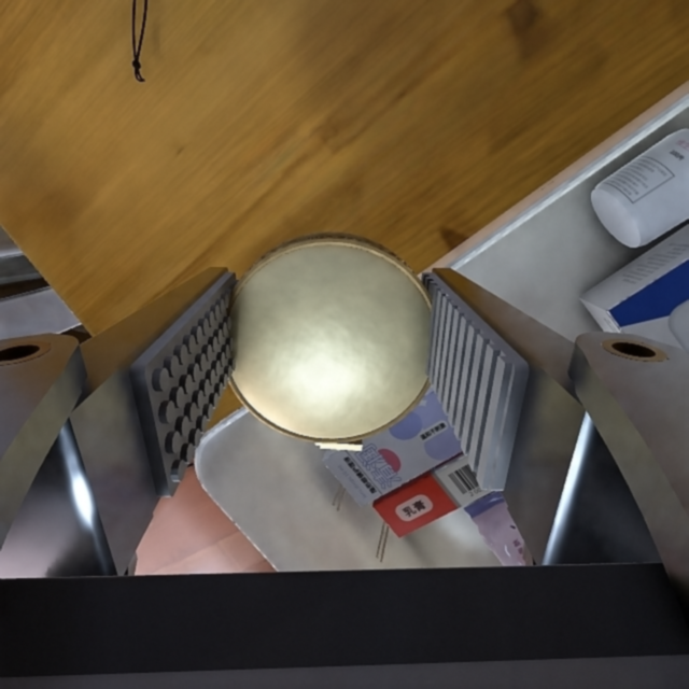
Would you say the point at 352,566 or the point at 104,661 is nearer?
the point at 104,661

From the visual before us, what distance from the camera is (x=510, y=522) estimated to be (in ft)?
0.709

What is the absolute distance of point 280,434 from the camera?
22.1 cm

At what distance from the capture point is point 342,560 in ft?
0.677

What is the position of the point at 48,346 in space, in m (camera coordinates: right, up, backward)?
(-0.031, 0.000, -0.043)

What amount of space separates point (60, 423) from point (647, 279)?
206mm

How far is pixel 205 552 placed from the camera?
3.840ft

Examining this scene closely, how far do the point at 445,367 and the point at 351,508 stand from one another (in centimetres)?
18.0

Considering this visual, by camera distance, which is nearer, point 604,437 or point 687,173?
point 604,437

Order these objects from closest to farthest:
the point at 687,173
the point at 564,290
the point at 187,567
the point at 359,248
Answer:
the point at 359,248 < the point at 687,173 < the point at 564,290 < the point at 187,567

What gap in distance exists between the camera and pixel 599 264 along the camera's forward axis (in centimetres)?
19.7

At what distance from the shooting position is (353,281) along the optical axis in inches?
3.40

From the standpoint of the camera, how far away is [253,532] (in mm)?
173

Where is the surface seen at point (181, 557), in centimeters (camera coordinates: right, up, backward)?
(-48.5, -63.2, -119.2)

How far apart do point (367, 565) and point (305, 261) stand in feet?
0.635

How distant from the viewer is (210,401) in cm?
7.7
